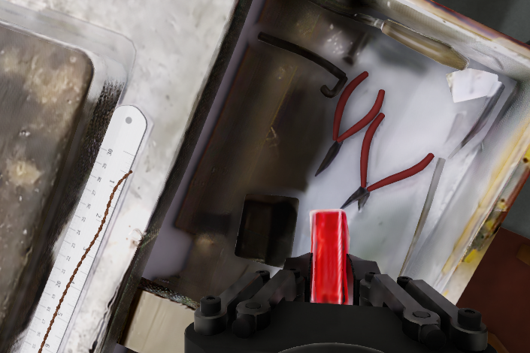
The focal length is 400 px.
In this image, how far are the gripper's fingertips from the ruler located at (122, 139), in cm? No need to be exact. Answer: About 15 cm from the ruler located at (122, 139).
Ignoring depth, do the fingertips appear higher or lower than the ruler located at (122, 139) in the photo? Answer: In the photo, the fingertips appear lower than the ruler located at (122, 139).
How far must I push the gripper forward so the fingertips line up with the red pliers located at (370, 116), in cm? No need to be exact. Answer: 25 cm ahead.
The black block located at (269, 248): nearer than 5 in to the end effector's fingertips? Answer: No.
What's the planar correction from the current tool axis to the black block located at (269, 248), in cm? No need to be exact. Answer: It's 7 cm to the left and 7 cm down.
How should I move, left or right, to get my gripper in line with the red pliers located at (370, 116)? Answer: For the red pliers located at (370, 116), it's right.
